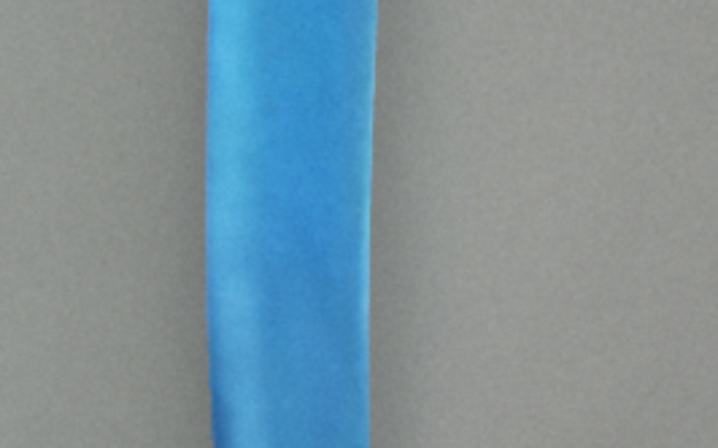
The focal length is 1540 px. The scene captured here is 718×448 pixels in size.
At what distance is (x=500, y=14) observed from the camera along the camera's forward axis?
9.8 cm

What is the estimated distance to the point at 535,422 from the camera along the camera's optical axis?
0.324ft

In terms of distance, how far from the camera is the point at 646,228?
0.323 feet

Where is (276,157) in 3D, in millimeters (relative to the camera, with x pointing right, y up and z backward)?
(-5, 4, -93)

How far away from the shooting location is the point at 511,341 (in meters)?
0.099

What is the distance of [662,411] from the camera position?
0.099 meters

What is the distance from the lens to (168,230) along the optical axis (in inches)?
3.88

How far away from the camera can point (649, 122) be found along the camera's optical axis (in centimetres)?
9.8

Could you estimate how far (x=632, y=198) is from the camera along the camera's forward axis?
0.098 meters

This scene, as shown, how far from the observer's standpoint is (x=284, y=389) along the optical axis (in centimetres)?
9.3
